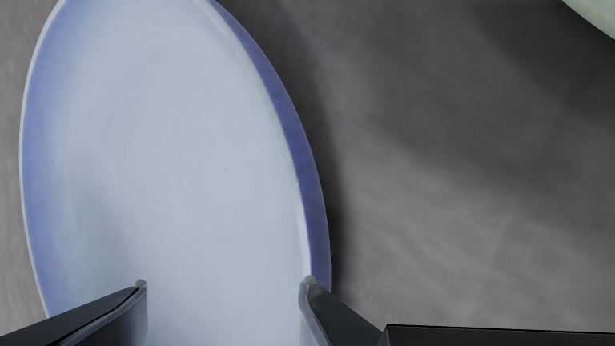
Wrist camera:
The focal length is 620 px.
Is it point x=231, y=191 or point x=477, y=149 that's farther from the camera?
Point x=231, y=191.

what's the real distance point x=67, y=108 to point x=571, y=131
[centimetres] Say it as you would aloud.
Twenty-three centimetres.

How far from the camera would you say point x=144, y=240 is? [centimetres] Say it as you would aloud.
Twenty-eight centimetres.

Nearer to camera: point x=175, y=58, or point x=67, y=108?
Point x=175, y=58.

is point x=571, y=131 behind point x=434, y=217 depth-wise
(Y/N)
N.

